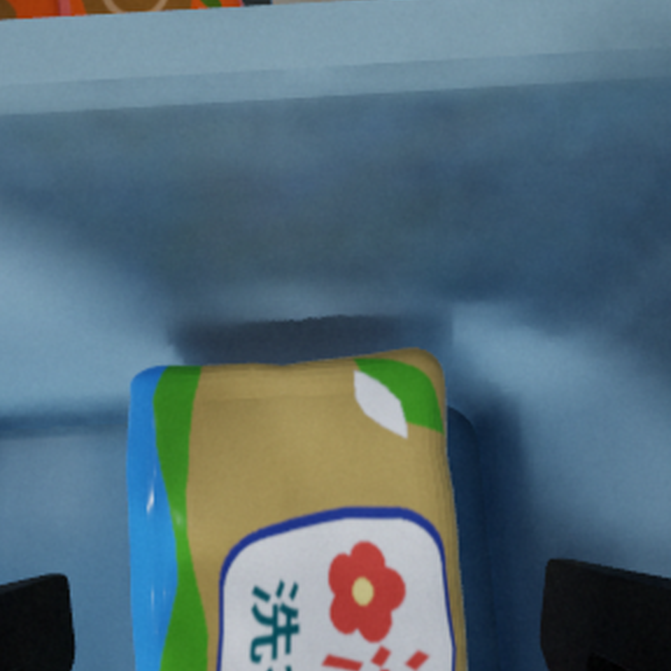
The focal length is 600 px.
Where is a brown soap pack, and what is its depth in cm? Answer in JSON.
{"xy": [245, 495], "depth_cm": 11.2}
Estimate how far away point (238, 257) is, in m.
0.10
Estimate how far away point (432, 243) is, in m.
0.10
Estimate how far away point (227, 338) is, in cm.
14.1
